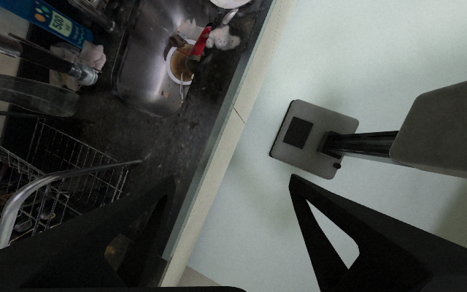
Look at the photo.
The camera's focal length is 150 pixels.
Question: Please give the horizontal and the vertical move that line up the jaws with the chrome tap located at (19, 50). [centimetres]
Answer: Roughly 36.9cm left and 10.3cm up.

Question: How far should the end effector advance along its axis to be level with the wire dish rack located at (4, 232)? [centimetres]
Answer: Still 6.4cm.

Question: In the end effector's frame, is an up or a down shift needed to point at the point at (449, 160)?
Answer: It's down.

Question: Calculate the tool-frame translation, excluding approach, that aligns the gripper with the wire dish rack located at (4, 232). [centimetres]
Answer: Shift 37.6cm left and 16.3cm down.

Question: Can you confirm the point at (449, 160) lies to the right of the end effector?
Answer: yes

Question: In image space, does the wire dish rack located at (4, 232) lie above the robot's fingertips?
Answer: No.

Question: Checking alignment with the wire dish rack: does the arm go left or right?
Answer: Pretty sure it's left.

